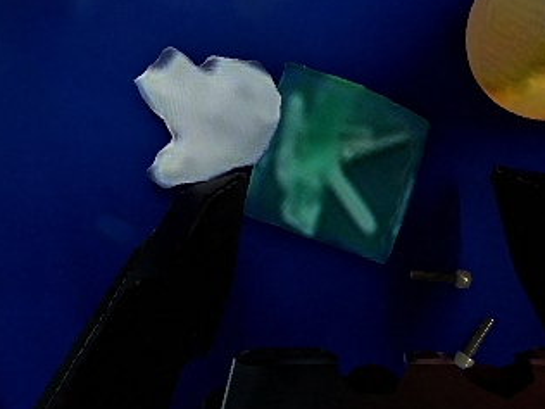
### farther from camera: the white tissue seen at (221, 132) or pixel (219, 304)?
The white tissue seen at (221, 132)

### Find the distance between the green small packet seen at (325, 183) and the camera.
About 4.7 inches

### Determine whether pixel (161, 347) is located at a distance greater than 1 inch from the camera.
Yes

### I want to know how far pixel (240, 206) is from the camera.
About 4.1 inches

